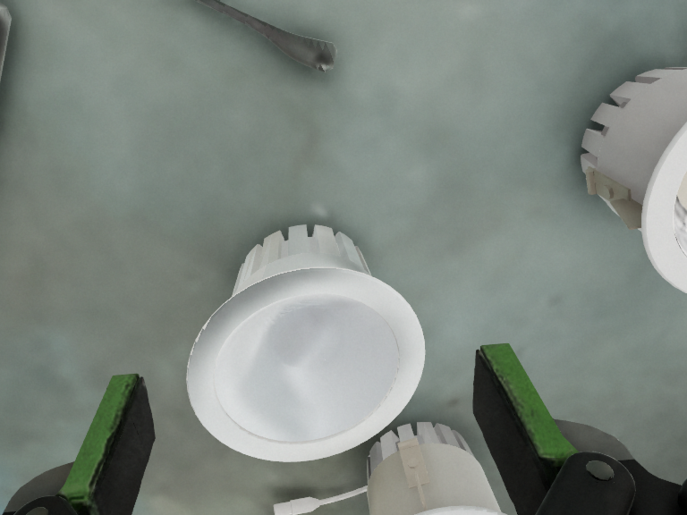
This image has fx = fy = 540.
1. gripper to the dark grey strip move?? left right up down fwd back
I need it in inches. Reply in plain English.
0.0 in to the left, 3.1 in up and 1.6 in forward from the fingertips.
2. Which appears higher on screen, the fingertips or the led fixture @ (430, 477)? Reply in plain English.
In the photo, the fingertips appear higher than the led fixture @ (430, 477).
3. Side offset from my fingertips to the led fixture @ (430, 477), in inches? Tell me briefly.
Looks like 1.9 in to the right.
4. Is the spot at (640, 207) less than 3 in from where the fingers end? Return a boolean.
false
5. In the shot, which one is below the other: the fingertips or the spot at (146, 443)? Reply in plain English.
The spot at (146, 443) appears below the fingertips in the shot.
